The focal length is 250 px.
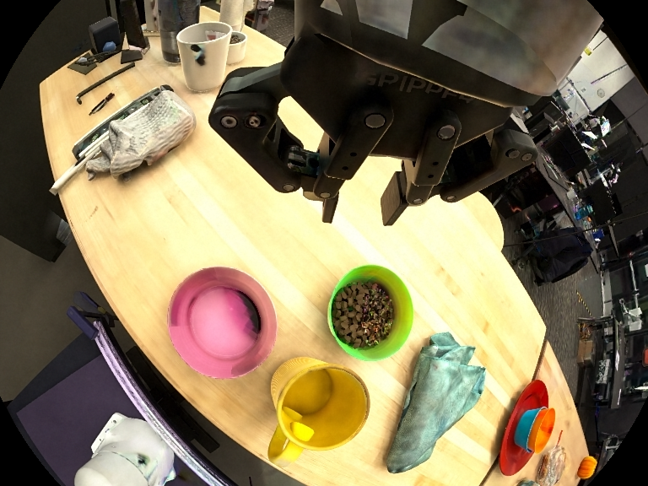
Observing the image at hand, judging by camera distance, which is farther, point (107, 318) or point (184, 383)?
point (107, 318)

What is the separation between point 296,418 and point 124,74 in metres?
0.723

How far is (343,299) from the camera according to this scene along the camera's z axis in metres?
0.321

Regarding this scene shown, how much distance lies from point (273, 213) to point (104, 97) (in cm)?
46.9

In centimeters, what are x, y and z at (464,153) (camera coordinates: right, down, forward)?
(7.7, -4.9, 11.3)

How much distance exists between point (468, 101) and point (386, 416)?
0.380 meters

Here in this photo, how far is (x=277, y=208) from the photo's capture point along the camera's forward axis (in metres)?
0.345

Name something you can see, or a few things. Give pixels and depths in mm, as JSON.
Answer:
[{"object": "blue bowl", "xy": [523, 427], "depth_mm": 317}, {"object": "yellow mug", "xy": [315, 398], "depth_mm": 270}, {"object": "white cup", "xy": [201, 43], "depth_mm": 263}, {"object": "pink bowl", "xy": [207, 319], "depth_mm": 266}, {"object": "teal cloth", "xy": [424, 415], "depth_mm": 257}, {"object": "grey cloth", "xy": [126, 153], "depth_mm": 244}]

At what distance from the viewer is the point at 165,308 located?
0.256 metres

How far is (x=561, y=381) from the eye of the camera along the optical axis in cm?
45.2

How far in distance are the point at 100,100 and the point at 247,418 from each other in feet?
2.072

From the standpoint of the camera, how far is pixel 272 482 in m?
0.854

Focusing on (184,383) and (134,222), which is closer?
(184,383)

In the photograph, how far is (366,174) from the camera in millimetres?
418

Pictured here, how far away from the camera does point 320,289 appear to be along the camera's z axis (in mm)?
327

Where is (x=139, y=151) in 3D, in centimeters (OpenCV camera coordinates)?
(-25.3, -12.6, 25.7)

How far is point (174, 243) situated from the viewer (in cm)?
28.4

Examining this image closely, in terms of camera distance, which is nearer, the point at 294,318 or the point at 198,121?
the point at 294,318
